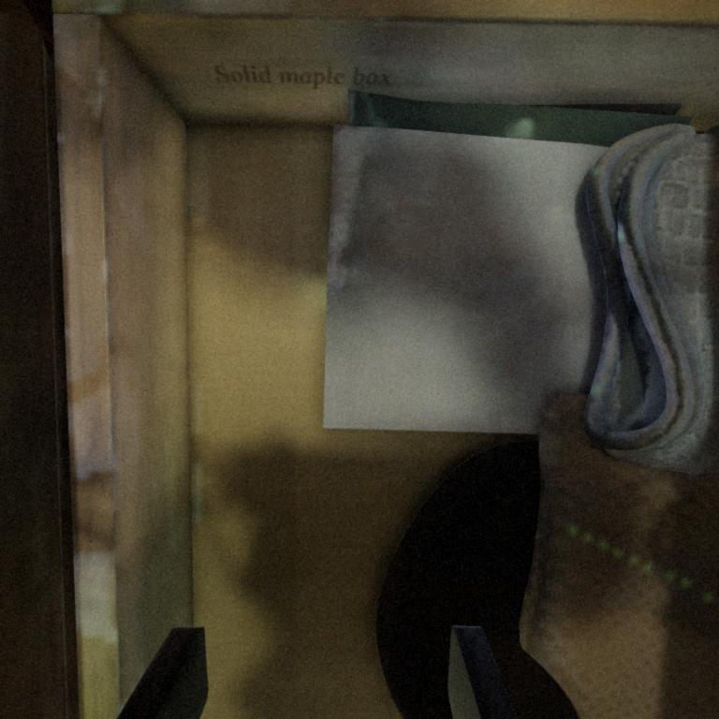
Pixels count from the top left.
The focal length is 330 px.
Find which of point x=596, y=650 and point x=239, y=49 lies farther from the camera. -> That would be point x=596, y=650.
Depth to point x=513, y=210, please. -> About 189 millimeters.
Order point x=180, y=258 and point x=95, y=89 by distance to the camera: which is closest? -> Point x=95, y=89, it seems.
